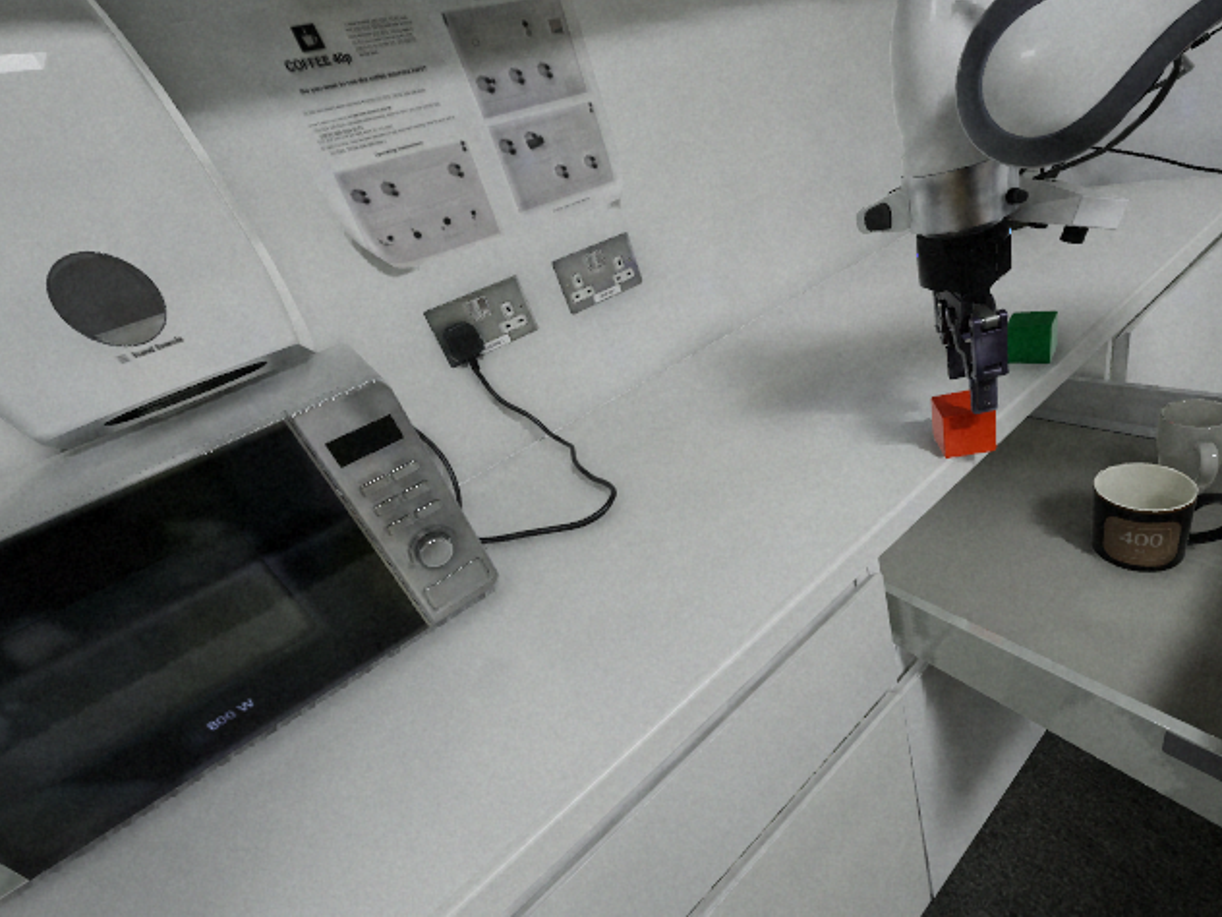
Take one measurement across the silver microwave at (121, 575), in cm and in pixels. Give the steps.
Physical span ≈ 32.8 cm
Edges: (48, 458), (233, 752)
Apparent span = √((233 − 48)² + (752 − 458)²) = 347 px
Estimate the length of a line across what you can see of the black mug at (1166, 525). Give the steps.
Physical span ≈ 11.4 cm
Edges: (1164, 570), (1169, 468)
Apparent span = √((1169 − 1164)² + (570 − 468)²) = 102 px
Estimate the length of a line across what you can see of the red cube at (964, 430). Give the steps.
Physical span ≈ 6.8 cm
Edges: (959, 390), (968, 454)
Apparent span = √((968 − 959)² + (454 − 390)²) = 65 px
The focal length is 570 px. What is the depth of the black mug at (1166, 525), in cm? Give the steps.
Depth = focal length × physical span ÷ apparent span = 570 × 11.4 ÷ 102 = 63.7 cm
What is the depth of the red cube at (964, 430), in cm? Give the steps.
Depth = focal length × physical span ÷ apparent span = 570 × 6.8 ÷ 65 = 59.6 cm
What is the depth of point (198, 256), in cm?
53.6
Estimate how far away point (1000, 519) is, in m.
0.771
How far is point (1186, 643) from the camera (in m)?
0.559
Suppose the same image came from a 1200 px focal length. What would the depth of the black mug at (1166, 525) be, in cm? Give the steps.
Depth = focal length × physical span ÷ apparent span = 1200 × 11.4 ÷ 102 = 134.1 cm
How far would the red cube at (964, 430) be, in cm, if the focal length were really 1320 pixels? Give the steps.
Depth = focal length × physical span ÷ apparent span = 1320 × 6.8 ÷ 65 = 138.1 cm
